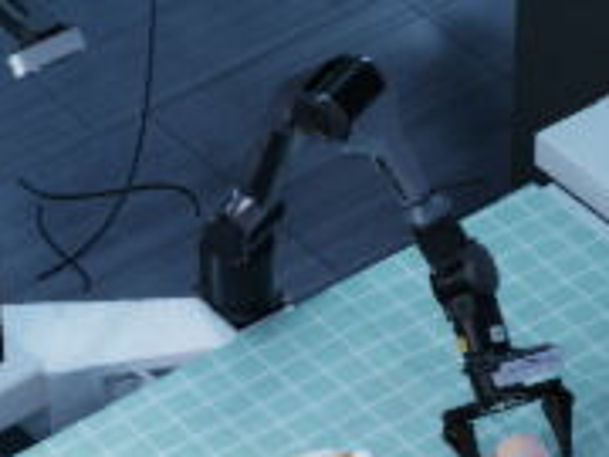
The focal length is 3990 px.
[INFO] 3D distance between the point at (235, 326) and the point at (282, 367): 0.09 metres
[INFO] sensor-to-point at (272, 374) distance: 4.68 metres
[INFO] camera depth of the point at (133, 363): 4.79 metres
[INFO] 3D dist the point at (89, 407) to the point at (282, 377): 0.29 metres
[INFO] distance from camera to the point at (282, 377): 4.68 metres
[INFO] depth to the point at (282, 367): 4.69 metres
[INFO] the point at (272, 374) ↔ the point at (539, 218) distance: 0.43 metres
